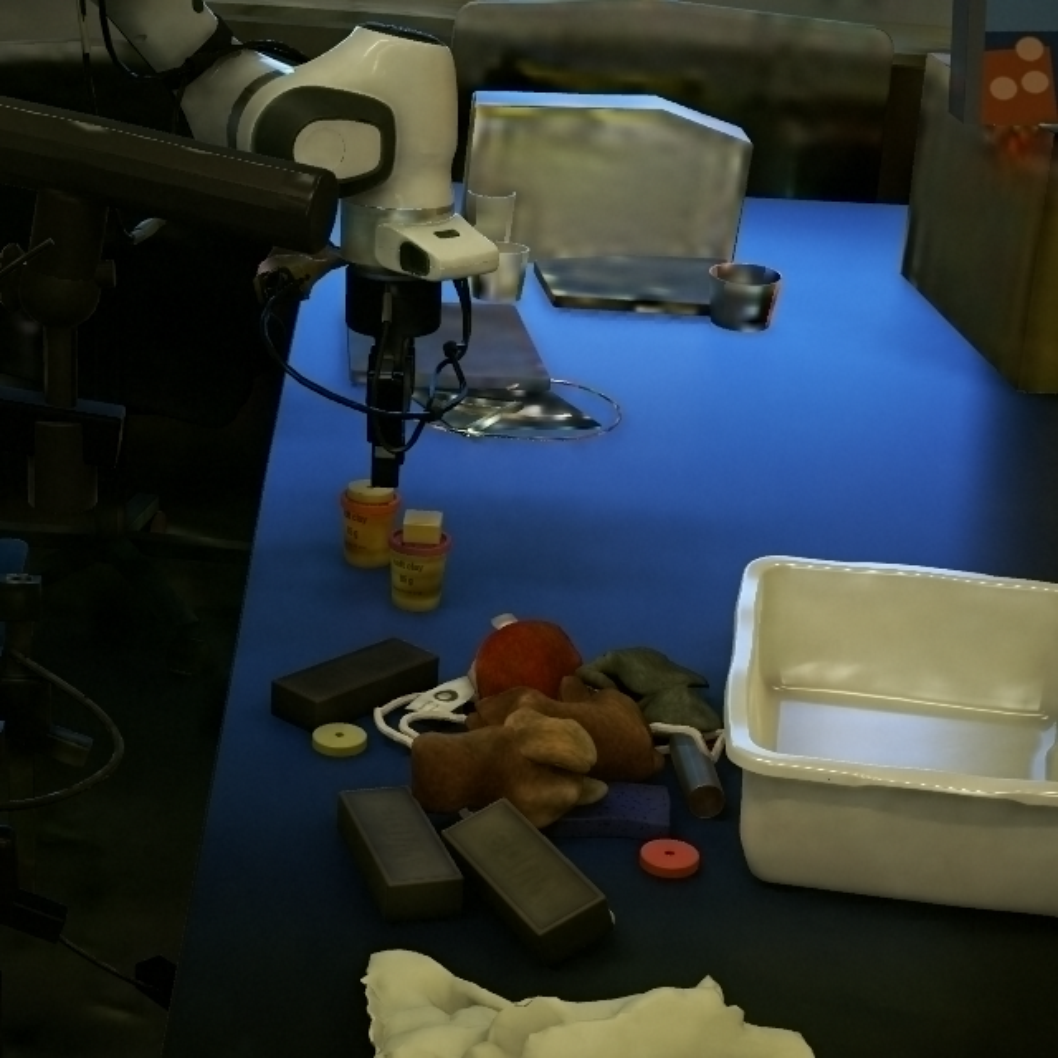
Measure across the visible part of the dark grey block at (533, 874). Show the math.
True size ≈ 5.4 cm
Edges: (494, 912), (558, 851)
Size in the image = √((558 − 494)² + (912 − 851)²) = 88 px
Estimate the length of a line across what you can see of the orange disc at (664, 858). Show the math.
True size ≈ 3.8 cm
Edges: (640, 858), (699, 858)
Size in the image = 699 − 640 = 59 px
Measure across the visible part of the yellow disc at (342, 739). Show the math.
True size ≈ 3.8 cm
Edges: (312, 739), (366, 739)
Size in the image = 366 − 312 = 54 px
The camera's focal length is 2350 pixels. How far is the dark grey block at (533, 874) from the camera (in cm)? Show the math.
Distance from the camera = focal length × true size ÷ size in the image = 2350 × 5.4 ÷ 88 = 144.2 cm
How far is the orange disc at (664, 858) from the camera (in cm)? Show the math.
Distance from the camera = focal length × true size ÷ size in the image = 2350 × 3.8 ÷ 59 = 151.4 cm
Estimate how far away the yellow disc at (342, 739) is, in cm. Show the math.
Distance from the camera = focal length × true size ÷ size in the image = 2350 × 3.8 ÷ 54 = 165.4 cm
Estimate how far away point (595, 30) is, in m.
3.475
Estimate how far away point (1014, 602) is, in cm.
175.1
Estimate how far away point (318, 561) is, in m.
1.985
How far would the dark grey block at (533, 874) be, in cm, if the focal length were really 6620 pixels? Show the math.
Distance from the camera = focal length × true size ÷ size in the image = 6620 × 5.4 ÷ 88 = 406.2 cm
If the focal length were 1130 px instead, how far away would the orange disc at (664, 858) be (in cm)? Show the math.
Distance from the camera = focal length × true size ÷ size in the image = 1130 × 3.8 ÷ 59 = 72.8 cm
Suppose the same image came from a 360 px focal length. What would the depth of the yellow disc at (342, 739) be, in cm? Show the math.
Distance from the camera = focal length × true size ÷ size in the image = 360 × 3.8 ÷ 54 = 25.3 cm
